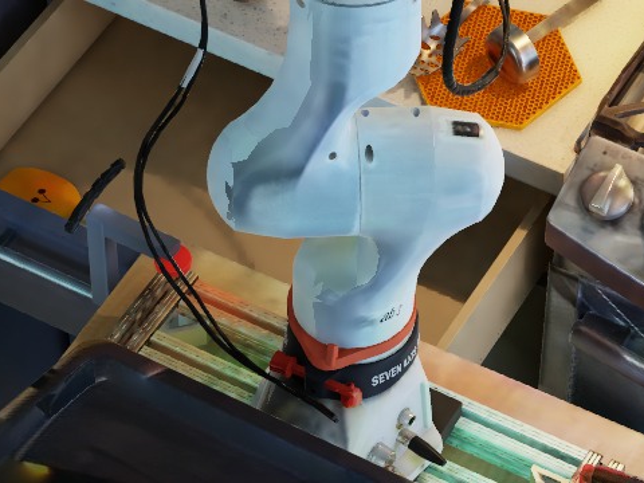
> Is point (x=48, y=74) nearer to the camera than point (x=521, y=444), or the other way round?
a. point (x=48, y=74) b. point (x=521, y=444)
b
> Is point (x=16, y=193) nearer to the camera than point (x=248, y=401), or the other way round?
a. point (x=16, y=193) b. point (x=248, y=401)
b
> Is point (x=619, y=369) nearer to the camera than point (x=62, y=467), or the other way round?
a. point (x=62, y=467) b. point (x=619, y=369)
a
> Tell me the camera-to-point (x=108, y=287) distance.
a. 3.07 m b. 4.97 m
a
